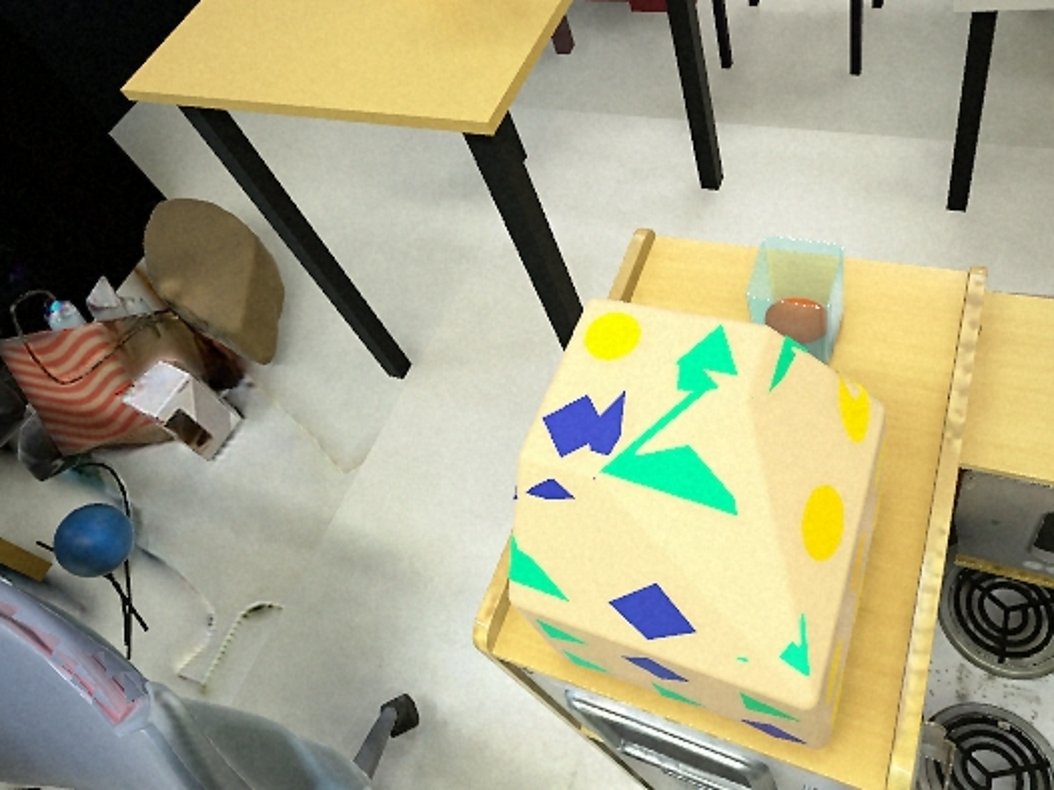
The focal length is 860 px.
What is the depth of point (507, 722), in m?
1.546
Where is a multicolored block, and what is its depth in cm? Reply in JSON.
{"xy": [758, 466], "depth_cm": 45.2}
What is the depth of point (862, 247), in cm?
193.1
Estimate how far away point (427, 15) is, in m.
1.260
